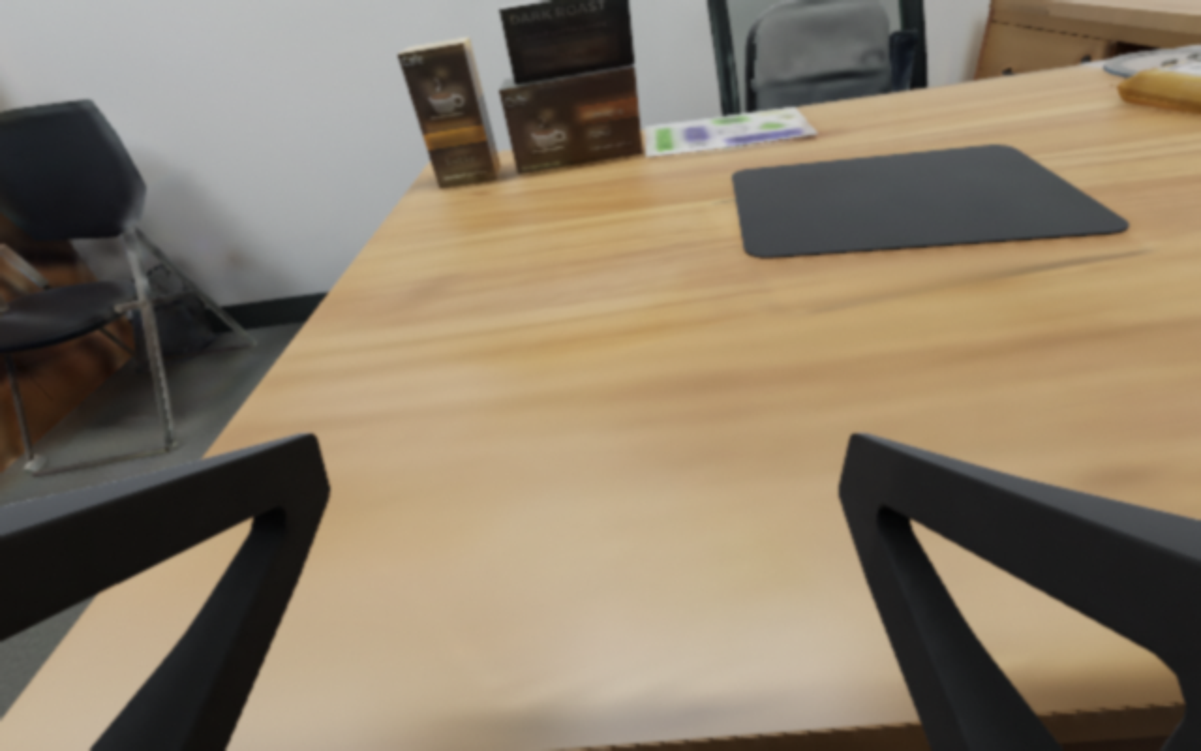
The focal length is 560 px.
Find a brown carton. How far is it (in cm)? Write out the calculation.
Position in the image: (552, 141)
Edges: (506, 127), (637, 107)
Size in pixels = √((637 − 506)² + (127 − 107)²) = 133 px
Real size ≈ 15.5 cm
Distance from the camera = focal length × real size / size in pixels = 560 × 15.5 / 133 = 65.3 cm
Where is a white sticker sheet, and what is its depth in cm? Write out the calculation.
Position in the image: (708, 137)
Edges: (645, 142), (806, 120)
Size in pixels = √((806 − 645)² + (142 − 120)²) = 162 px
Real size ≈ 19.8 cm
Distance from the camera = focal length × real size / size in pixels = 560 × 19.8 / 162 = 68.4 cm
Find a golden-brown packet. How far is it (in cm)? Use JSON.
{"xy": [1185, 83], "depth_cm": 54.0}
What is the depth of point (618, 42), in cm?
63.0
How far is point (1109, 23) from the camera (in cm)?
101.1
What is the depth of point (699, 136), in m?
0.700
